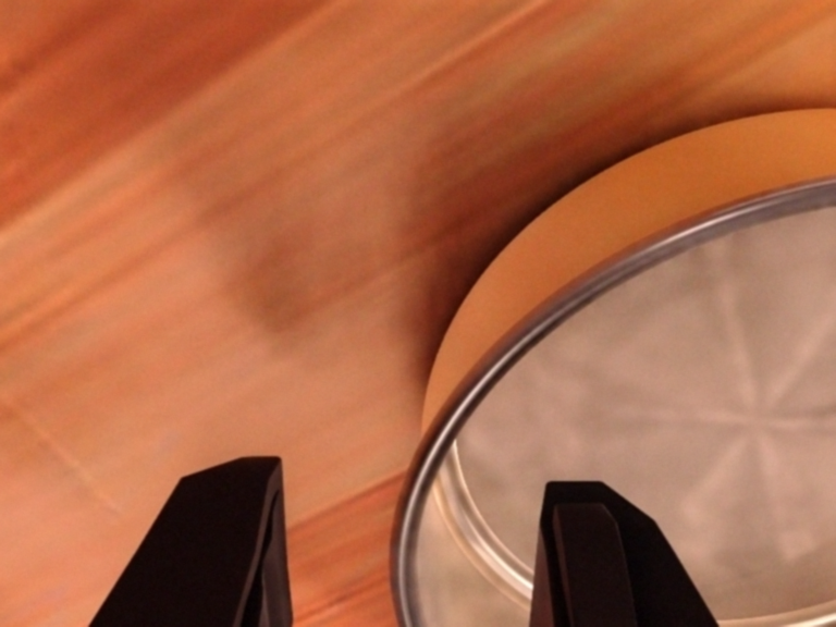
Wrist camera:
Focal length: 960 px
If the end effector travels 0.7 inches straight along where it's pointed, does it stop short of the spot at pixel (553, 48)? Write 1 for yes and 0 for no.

1

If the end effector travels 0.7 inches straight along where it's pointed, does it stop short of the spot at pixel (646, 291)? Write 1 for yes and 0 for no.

1

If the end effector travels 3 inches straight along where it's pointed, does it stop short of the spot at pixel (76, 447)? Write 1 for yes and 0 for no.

0

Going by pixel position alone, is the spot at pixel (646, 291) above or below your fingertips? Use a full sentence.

In the photo, the spot at pixel (646, 291) is above the fingertips.

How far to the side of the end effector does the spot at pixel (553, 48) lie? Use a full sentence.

Taken left-right from the claw, the spot at pixel (553, 48) is located 1.6 centimetres to the right.

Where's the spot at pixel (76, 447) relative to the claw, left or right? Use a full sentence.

For alignment with the spot at pixel (76, 447), the direction of travel is left.

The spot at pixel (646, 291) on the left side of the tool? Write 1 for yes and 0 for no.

0

